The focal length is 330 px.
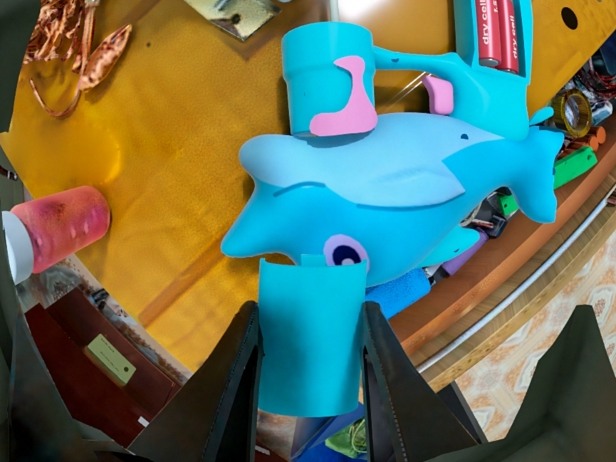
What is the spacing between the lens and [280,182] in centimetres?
12.7

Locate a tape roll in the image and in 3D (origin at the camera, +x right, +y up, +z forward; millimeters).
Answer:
[558,104], at (262, 131, 252)

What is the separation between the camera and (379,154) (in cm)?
12.4

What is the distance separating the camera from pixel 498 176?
0.131m

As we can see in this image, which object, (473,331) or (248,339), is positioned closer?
(248,339)

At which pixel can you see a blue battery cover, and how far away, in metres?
(321, 316), 0.103 metres

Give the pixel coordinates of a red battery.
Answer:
[486, 39]

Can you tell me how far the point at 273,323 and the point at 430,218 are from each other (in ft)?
0.247

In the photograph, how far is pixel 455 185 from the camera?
122 mm

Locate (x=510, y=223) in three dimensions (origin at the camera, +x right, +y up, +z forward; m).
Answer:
(0.227, 0.007, 0.317)

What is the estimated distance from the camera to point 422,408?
0.061 m

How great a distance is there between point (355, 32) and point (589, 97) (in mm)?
358

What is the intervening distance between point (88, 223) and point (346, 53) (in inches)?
6.23

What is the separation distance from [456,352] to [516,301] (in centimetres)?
7.4

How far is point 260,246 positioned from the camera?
0.138m

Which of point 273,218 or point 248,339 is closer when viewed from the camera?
point 248,339

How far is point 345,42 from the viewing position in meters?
0.113

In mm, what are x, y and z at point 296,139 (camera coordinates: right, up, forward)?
(-5, 39, 135)

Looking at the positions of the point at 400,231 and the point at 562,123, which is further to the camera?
the point at 562,123

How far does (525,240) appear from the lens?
277 millimetres

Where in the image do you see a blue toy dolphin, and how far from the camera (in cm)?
[326, 208], 12.5 cm
